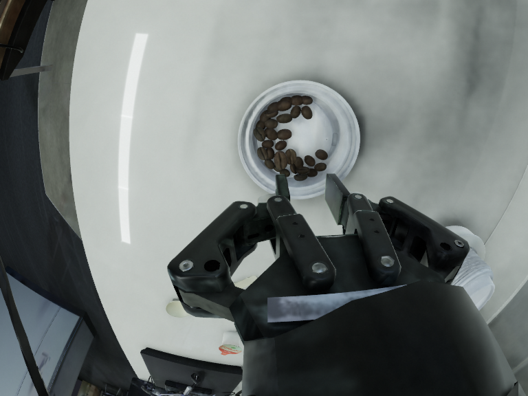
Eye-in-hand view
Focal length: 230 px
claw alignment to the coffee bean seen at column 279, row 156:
left 19 mm and up 16 mm
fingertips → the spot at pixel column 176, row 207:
125 mm
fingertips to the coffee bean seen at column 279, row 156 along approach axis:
17 mm
